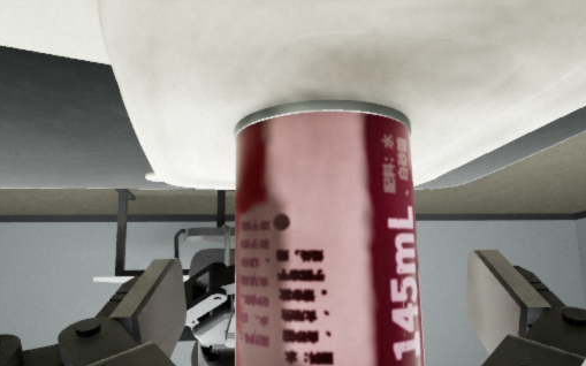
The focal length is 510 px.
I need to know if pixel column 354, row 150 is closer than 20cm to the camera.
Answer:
yes
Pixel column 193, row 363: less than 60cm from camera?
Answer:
yes
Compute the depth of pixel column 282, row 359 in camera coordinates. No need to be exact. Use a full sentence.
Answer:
The depth of pixel column 282, row 359 is 12cm.
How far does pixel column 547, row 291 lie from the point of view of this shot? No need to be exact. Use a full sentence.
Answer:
The estimated depth of pixel column 547, row 291 from the camera is 12cm.
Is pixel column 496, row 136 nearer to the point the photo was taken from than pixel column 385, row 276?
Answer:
no
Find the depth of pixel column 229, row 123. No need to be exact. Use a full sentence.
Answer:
Seen from the camera, pixel column 229, row 123 lies at a depth of 15cm.
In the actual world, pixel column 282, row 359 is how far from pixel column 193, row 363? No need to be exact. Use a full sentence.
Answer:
Pixel column 193, row 363 lies at a distance from pixel column 282, row 359 of about 33cm.
